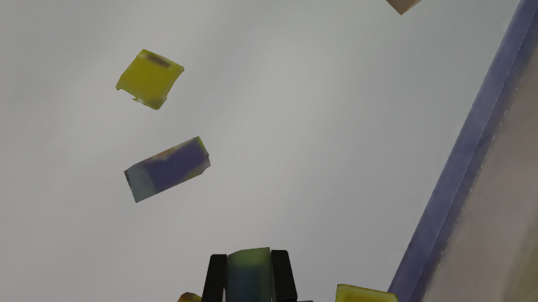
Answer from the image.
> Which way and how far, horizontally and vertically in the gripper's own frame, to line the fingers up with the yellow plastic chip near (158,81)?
Left by 6.6 cm, up by 6.3 cm
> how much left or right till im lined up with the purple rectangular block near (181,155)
Left by 4.6 cm
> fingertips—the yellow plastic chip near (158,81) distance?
13.0 cm
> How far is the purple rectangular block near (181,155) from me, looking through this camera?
14.6 cm
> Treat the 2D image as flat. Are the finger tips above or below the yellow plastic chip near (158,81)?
Below
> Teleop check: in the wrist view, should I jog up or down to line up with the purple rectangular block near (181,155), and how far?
Up by 2.0 cm
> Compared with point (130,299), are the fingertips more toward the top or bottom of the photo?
Top
